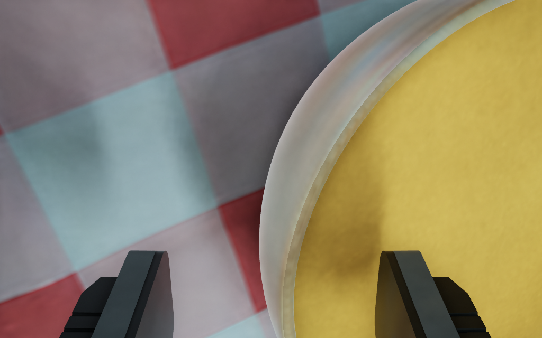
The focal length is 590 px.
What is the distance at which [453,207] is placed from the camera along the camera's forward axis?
5.12 inches

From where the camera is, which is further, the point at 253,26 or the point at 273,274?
the point at 253,26

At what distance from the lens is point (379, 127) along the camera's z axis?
0.112 metres

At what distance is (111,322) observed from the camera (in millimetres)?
91

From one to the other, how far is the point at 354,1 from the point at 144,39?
0.177 ft

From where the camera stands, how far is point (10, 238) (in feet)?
0.460

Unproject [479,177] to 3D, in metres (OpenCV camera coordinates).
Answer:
(0.046, 0.002, 0.129)

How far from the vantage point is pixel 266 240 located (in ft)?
0.386

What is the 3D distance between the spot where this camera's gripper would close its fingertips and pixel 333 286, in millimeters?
18

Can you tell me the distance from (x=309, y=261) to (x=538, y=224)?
0.206 feet

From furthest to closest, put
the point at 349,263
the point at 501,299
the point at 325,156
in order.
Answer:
the point at 501,299 > the point at 349,263 > the point at 325,156

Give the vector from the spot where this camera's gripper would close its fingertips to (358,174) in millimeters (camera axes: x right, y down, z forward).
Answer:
(16, -25, 1)

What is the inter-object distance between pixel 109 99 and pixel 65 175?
21 mm

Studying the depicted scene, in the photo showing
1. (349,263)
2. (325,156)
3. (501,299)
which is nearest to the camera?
(325,156)

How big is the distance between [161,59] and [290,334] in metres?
0.068

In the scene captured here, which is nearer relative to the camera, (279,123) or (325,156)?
(325,156)

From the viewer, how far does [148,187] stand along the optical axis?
14.9 cm

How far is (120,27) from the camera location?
13.0 cm

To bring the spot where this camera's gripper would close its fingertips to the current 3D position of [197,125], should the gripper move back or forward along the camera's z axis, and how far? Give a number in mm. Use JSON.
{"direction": "forward", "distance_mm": 34}

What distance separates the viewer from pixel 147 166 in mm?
147

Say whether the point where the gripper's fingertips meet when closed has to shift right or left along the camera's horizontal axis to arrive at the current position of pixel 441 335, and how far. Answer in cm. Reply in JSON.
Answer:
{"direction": "right", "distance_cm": 2.5}

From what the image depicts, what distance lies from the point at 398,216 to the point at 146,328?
59 mm

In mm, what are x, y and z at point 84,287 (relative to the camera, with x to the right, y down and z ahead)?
(-48, 31, 152)

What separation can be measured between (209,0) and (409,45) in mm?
55

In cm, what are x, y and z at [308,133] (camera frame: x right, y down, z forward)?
(0.7, -0.7, 10.9)

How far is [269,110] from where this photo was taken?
153mm
